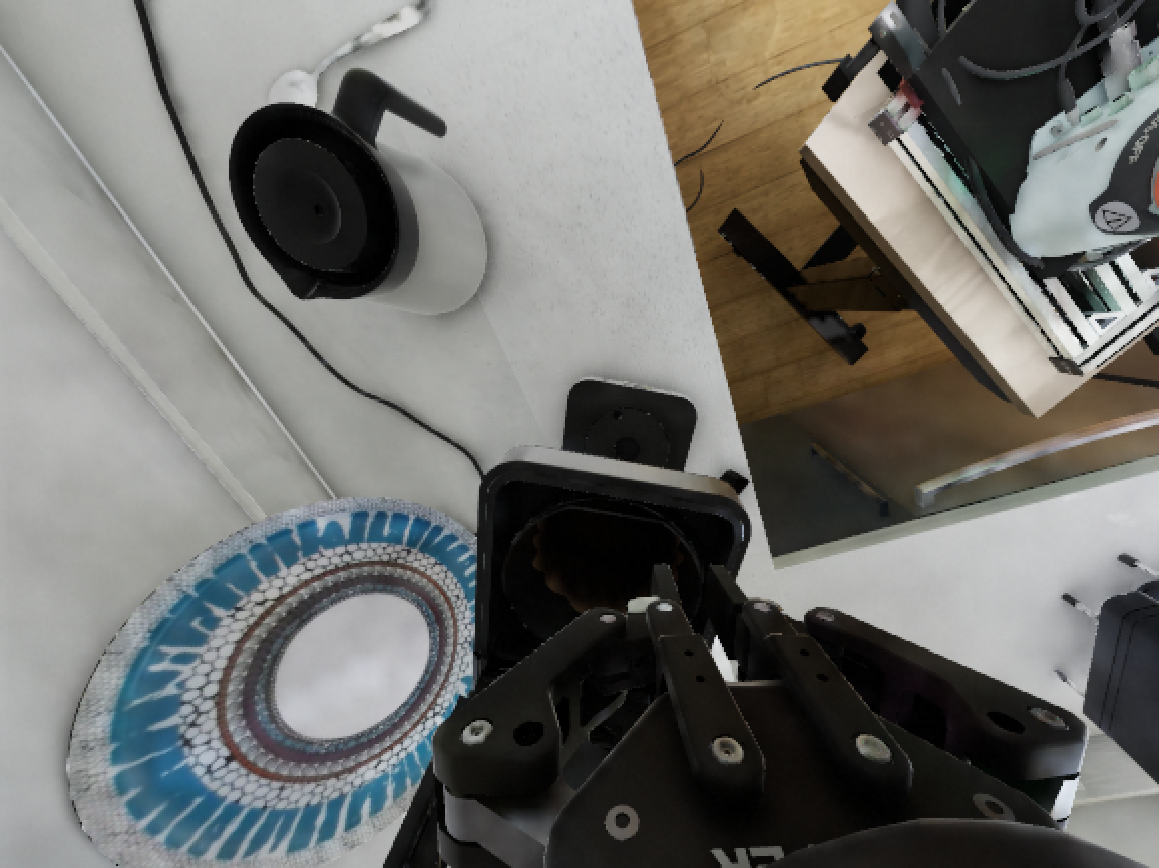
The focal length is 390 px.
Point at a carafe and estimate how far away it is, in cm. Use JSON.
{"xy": [438, 225], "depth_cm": 36.9}
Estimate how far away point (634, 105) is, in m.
0.42
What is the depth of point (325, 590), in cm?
47.8
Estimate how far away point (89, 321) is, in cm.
41.9
